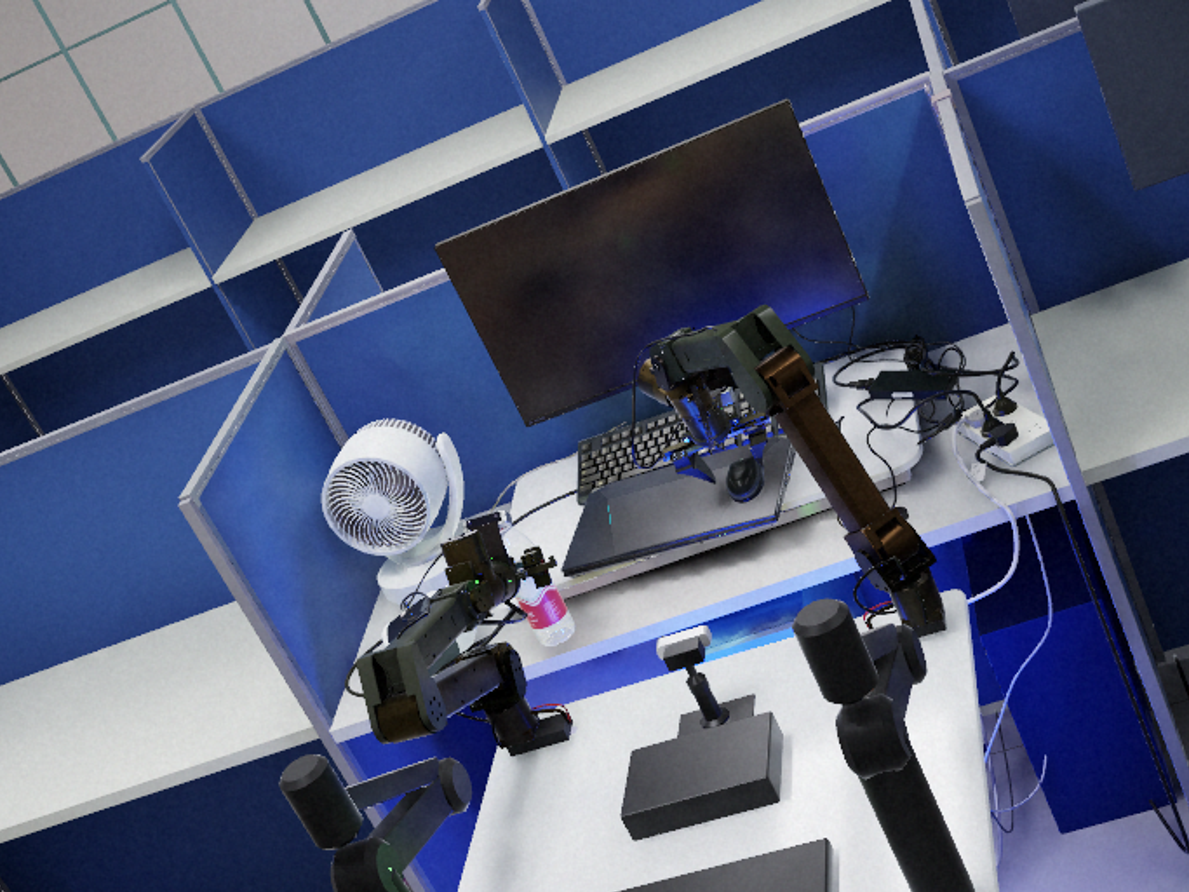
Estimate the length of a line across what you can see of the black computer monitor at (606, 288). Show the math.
True size ≈ 60.9 cm
Opposite edges: (482, 339), (828, 198)
Apparent size = √((828 - 482)² + (339 - 198)²) = 374 px
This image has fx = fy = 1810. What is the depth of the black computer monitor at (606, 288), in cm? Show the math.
Depth = focal length × true size / apparent size = 1810 × 60.9 / 374 = 294.7 cm
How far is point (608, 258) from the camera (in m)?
2.909
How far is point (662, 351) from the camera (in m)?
2.560
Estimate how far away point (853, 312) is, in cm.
306.0
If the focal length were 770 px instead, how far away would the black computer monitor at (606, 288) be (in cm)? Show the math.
Depth = focal length × true size / apparent size = 770 × 60.9 / 374 = 125.4 cm
